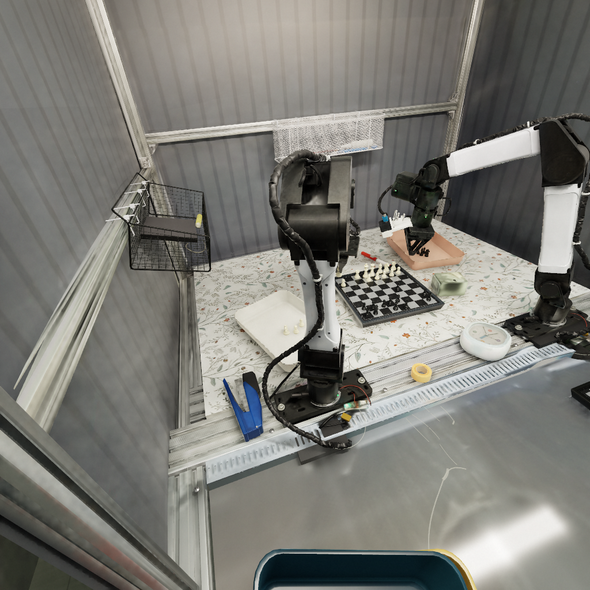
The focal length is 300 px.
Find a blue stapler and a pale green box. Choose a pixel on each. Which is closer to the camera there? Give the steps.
Blue stapler: pixel (248, 419), depth: about 57.2 cm
Pale green box: pixel (443, 280), depth: about 87.1 cm
Comparison: 57.2 < 87.1
Closer to the camera: blue stapler
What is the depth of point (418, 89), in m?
1.12
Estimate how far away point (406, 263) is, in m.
1.05
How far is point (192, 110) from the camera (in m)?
0.95
